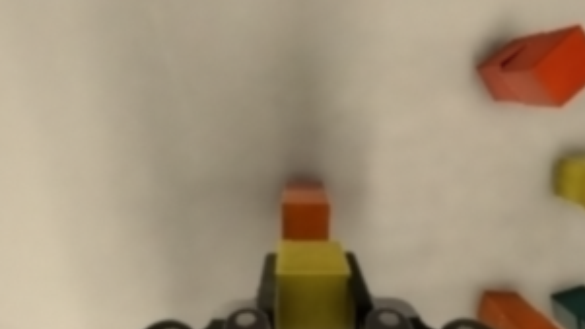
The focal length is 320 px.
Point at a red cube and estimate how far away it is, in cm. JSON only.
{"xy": [558, 63], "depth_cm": 14.5}
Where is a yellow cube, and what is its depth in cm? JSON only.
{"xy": [321, 269], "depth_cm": 10.9}
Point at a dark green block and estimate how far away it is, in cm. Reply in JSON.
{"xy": [578, 306], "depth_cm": 22.7}
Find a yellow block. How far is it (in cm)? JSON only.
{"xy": [566, 176], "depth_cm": 20.6}
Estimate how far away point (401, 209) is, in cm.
22.3
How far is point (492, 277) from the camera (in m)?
0.24
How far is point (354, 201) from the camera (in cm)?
22.2
